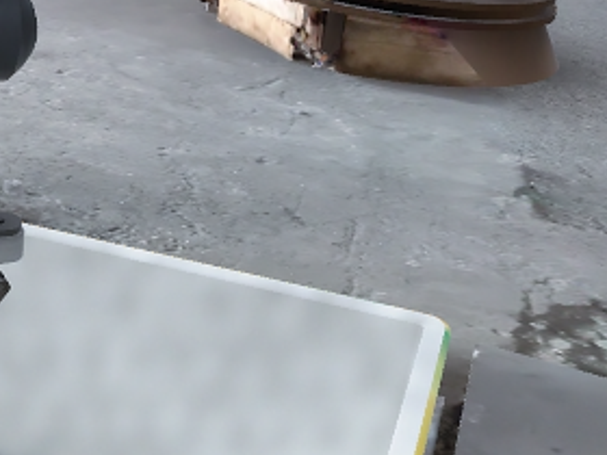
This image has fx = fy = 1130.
how far away is the surface at (510,449) from the camera in this shot
(in metres) No need to be exact.
1.5 meters.

how about the surface at (248,382), is it farther than 0.6 meters from the camera
True or false?
True.

What depth does the camera see the surface at (553,401) at, in metres? No need to be exact.
1.6 meters.

Between the surface at (248,382) and the surface at (510,449), how far is it, in metres? No need to be exact.
0.5 meters.

Under 0.9 meters from the camera, the surface at (27,323)? True or false?
False.

What's the distance from my viewpoint to the surface at (311,300), in metres? No need to be exact.
1.1 meters.

Report the depth value at the surface at (100,397). (in metres) No need to be exact.
1.2 meters.

Please tell me the depth of the surface at (137,263) as seen from the camera. (in metres) No need to be exact.
1.1 meters.

